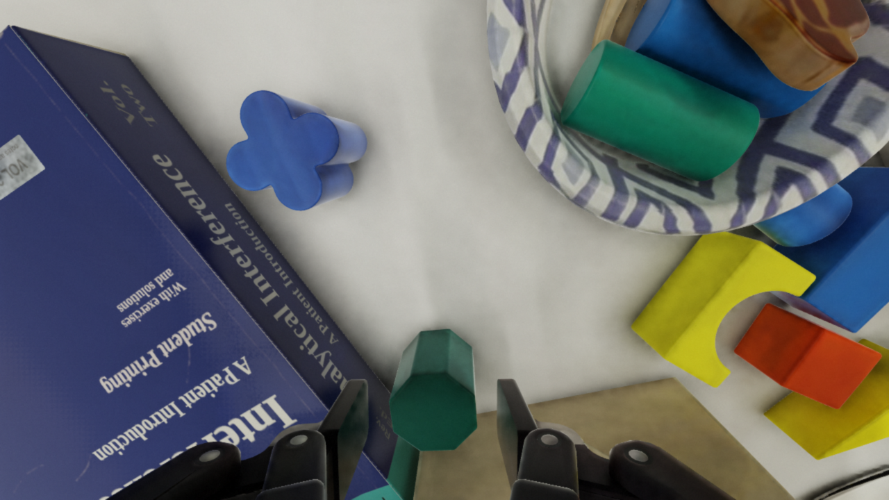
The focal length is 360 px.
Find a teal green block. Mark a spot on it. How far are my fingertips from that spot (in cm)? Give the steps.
Where the fingertips would meet: at (432, 399), depth ≈ 13.5 cm
Teal green block: at (442, 384), depth ≈ 14.9 cm
Ahead = object depth − fingertip depth = 14.9 − 13.5 = 1.4 cm
Right of the fingertips ≈ 0.4 cm
Down from the fingertips ≈ -0.1 cm
Total distance = √(ahead² + right² + down²) = √(1.4² + 0.4² + (-0.1)²) = 1.5 cm
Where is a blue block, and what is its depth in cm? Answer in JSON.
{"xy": [281, 156], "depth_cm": 12.7}
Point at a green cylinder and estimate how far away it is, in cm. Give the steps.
Pixel: (674, 136)
Edges: (575, 77), (744, 152)
Span in pixels = √((744 − 575)² + (152 − 77)²) = 185 px
Actual span ≈ 6.4 cm
Depth = focal length × actual span / span in pixels = 360 × 6.4 / 185 = 12.5 cm
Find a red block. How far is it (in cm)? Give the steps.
Pixel: (836, 372)
Edges: (790, 390), (820, 325)
Span in pixels = √((820 − 790)² + (390 − 325)²) = 72 px
Actual span ≈ 3.1 cm
Depth = focal length × actual span / span in pixels = 360 × 3.1 / 72 = 15.5 cm
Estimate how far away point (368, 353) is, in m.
0.19
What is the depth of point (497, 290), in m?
0.18
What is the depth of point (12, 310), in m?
0.14
